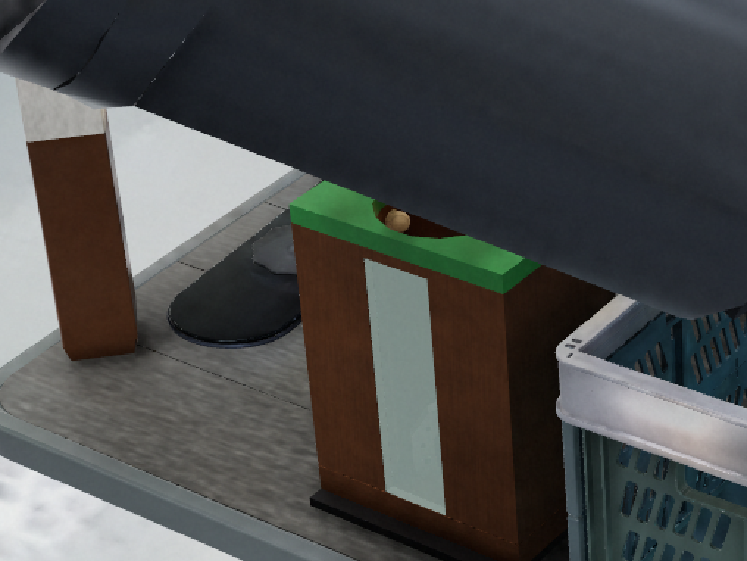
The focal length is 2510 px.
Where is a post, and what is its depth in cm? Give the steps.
Pixel: (63, 190)
Edges: (39, 222), (121, 207)
Size in pixels = sqrt((121 - 39)^2 + (222 - 207)^2) = 83 px
Physical size ≈ 4.5 cm
Depth = focal length * physical size / size in pixels = 2510 * 4.5 / 83 = 136.1 cm
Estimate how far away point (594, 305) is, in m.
1.18
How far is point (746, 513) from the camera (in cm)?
107.3
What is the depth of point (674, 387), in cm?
106.4
